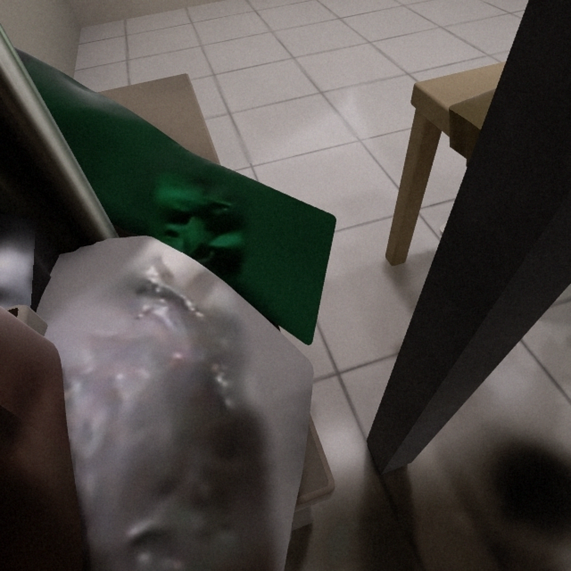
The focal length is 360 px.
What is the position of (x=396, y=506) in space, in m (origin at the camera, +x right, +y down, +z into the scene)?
(0.144, 0.287, 0.471)

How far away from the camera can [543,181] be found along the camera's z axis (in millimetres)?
124

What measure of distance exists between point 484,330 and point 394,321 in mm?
460

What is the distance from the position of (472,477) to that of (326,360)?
0.829ft

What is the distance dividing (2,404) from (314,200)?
0.79 meters

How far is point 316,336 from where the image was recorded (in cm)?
63.2

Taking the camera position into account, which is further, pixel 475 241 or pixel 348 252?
pixel 348 252

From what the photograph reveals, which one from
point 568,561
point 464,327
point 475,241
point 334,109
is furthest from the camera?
point 334,109

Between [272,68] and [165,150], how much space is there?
1110mm

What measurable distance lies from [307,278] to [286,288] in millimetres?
20

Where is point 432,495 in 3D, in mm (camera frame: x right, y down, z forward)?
(192, 275, 475)

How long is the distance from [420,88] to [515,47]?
395 mm

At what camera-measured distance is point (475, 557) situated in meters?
0.43

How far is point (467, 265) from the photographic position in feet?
0.58

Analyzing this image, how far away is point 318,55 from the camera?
53.35 inches

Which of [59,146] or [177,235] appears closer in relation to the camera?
[59,146]

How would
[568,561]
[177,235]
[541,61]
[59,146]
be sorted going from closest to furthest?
1. [541,61]
2. [59,146]
3. [177,235]
4. [568,561]

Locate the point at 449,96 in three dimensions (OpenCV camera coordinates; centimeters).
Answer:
(19.9, -23.0, 44.2)

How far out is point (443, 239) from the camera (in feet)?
0.62

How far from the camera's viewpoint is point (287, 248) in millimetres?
324

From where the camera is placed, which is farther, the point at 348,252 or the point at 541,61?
the point at 348,252

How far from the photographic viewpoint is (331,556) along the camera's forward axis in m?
0.45

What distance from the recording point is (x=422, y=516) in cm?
46.3
